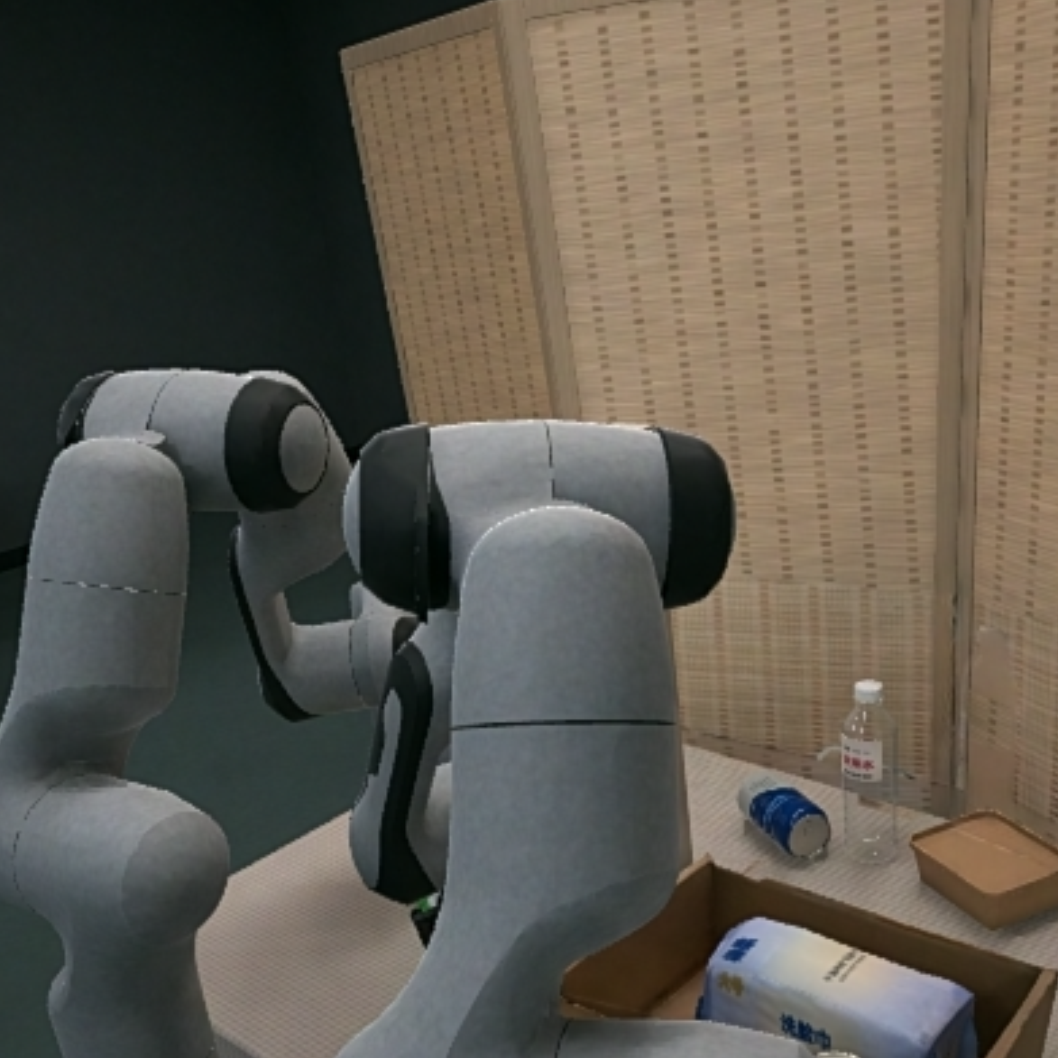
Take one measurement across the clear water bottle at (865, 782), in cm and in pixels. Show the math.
Actual size ≈ 6.1 cm
Opposite edges: (841, 782), (898, 782)
Apparent size = 898 − 841 = 57 px
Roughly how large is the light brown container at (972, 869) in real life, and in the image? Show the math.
Actual size ≈ 15.2 cm
Opposite edges: (925, 829), (1053, 906)
Apparent size = √((1053 − 925)² + (906 − 829)²) = 149 px
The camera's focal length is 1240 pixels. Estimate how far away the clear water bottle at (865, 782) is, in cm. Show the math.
Distance from the camera = focal length × actual size / apparent size = 1240 × 6.1 / 57 = 132.7 cm
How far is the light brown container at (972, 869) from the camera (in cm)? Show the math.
Distance from the camera = focal length × actual size / apparent size = 1240 × 15.2 / 149 = 126.5 cm
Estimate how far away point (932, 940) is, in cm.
109.0
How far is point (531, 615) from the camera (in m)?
0.564
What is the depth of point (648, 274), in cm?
168.2
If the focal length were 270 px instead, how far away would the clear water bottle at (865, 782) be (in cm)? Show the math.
Distance from the camera = focal length × actual size / apparent size = 270 × 6.1 / 57 = 28.9 cm
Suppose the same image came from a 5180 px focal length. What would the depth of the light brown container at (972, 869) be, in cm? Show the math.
Distance from the camera = focal length × actual size / apparent size = 5180 × 15.2 / 149 = 528.4 cm
